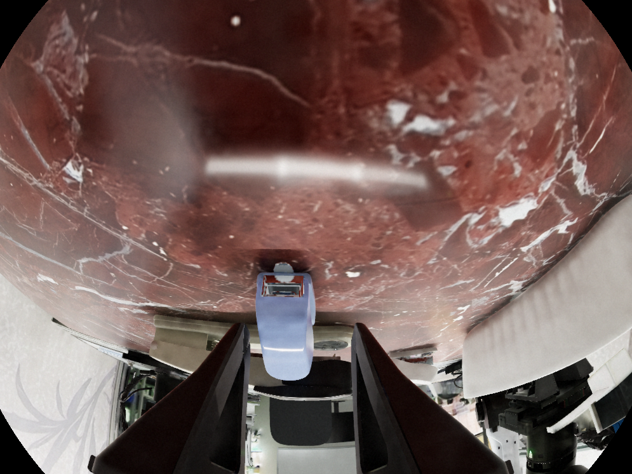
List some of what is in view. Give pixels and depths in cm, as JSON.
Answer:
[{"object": "blue small stapler", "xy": [295, 321], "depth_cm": 9.0}, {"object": "white container", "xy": [587, 283], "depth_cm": 7.7}]

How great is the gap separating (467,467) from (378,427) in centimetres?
5.2

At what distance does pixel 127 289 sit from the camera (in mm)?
125

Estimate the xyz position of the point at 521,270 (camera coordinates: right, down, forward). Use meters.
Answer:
(0.129, 0.021, 0.116)

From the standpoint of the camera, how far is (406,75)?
4.5 cm

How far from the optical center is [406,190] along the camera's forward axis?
7.2cm

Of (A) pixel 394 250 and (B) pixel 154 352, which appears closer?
(A) pixel 394 250

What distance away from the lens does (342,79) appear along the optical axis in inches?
1.84

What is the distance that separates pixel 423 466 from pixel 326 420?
6.298ft

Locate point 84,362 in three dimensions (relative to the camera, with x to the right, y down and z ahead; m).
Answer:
(-0.572, 0.309, 0.360)

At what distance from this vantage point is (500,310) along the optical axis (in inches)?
6.20

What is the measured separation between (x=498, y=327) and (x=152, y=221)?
23.1cm

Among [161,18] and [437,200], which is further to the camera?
[437,200]

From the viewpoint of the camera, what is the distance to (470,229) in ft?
0.283

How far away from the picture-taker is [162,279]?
0.113m

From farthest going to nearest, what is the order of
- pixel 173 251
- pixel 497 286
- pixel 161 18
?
pixel 497 286
pixel 173 251
pixel 161 18

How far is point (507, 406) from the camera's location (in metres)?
0.278
